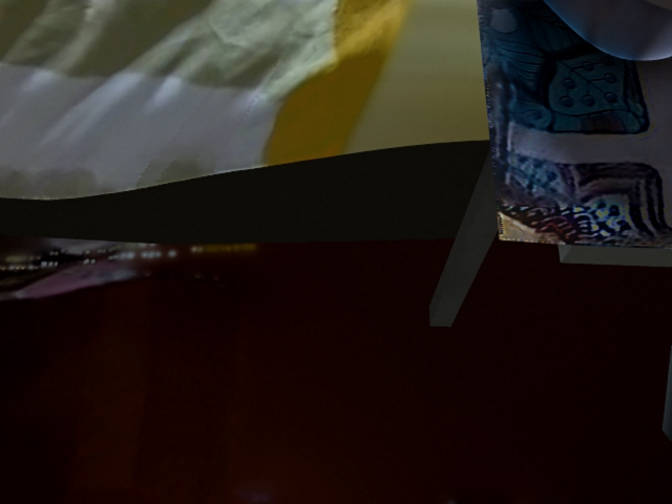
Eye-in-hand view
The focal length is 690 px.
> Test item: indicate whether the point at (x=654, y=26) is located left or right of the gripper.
Right.
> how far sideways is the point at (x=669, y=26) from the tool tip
Right 5.4 inches.
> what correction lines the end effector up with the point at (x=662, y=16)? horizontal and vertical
Right 5.2 inches / up 1.2 inches.
